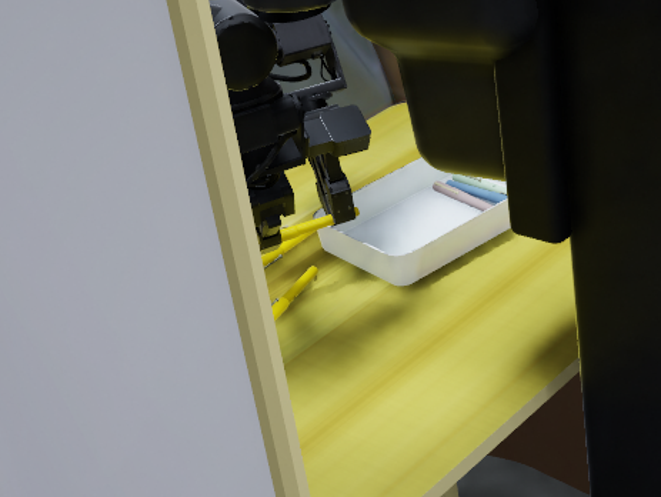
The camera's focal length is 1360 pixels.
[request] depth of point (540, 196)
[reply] 125.3 cm
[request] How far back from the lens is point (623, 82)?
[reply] 115.6 cm
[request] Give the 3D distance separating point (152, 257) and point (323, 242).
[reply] 97.2 cm
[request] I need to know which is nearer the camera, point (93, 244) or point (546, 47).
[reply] Point (93, 244)
